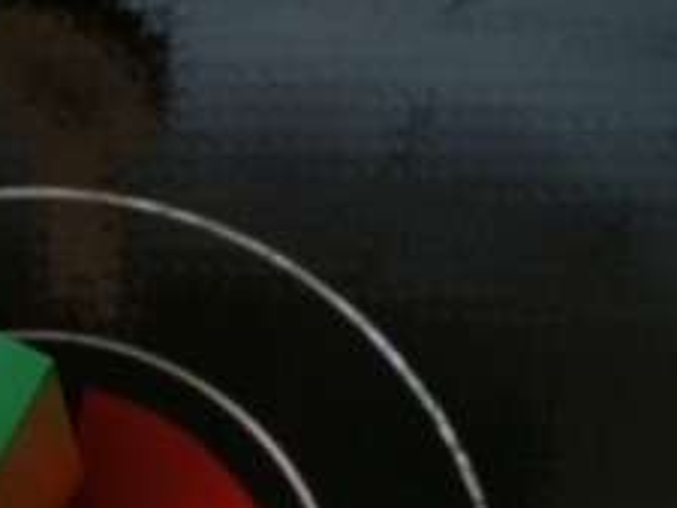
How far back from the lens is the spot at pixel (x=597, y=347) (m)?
0.18 m.
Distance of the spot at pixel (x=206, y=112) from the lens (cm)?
19 cm.
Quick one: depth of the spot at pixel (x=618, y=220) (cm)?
18 cm.
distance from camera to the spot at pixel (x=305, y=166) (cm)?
18 cm.
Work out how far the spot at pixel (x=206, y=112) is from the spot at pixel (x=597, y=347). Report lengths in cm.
5 cm.
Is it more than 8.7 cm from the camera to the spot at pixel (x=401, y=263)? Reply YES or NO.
YES.
